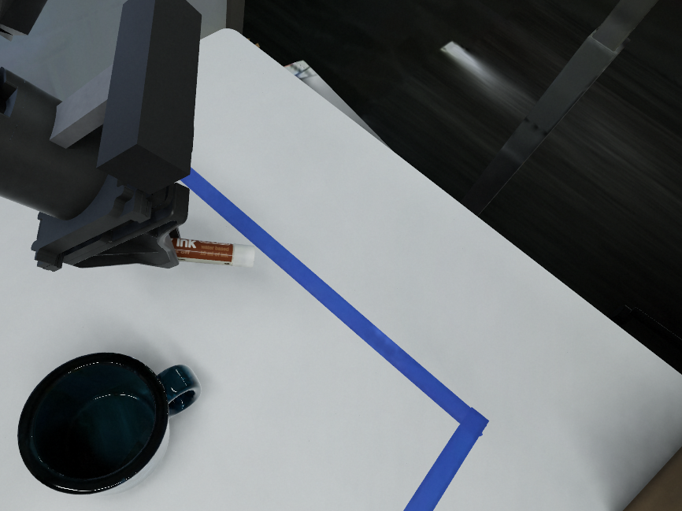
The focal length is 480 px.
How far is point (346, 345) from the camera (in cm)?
53.5
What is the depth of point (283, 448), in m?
0.469
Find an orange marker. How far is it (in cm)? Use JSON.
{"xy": [243, 252], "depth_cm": 36.5}
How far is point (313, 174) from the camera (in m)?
0.641
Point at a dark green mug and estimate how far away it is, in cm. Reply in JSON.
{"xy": [115, 443], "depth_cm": 42.7}
